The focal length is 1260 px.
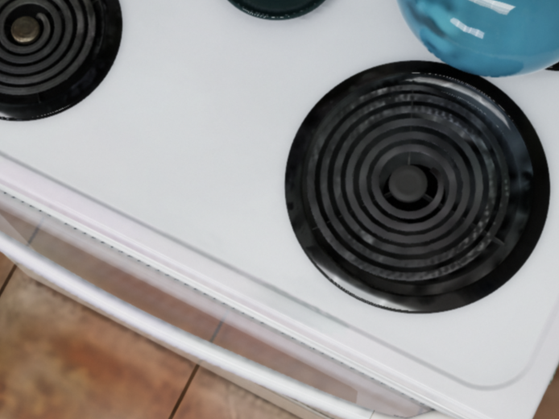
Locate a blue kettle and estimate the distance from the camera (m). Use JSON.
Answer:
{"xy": [442, 10], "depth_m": 1.134}

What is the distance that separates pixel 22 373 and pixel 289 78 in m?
1.01

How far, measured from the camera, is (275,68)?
1230 millimetres

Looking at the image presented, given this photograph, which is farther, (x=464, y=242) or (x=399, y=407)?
(x=399, y=407)

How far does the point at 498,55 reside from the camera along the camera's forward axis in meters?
1.14

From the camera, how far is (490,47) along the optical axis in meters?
1.13

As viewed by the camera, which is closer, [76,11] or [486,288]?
[486,288]

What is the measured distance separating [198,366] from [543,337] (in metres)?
0.98

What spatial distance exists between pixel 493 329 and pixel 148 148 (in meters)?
0.37

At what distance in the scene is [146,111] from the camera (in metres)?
1.22

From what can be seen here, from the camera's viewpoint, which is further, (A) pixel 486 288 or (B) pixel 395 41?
(B) pixel 395 41

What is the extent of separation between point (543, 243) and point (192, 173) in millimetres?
335

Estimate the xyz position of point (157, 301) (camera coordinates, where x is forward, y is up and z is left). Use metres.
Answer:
(1.480, -0.108, 0.144)

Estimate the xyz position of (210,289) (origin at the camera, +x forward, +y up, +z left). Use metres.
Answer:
(1.221, -0.078, 0.067)

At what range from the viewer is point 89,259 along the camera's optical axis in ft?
4.71

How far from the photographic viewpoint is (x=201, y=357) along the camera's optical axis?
4.011 feet

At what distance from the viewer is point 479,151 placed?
1.23 m

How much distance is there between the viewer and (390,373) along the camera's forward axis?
1.14m
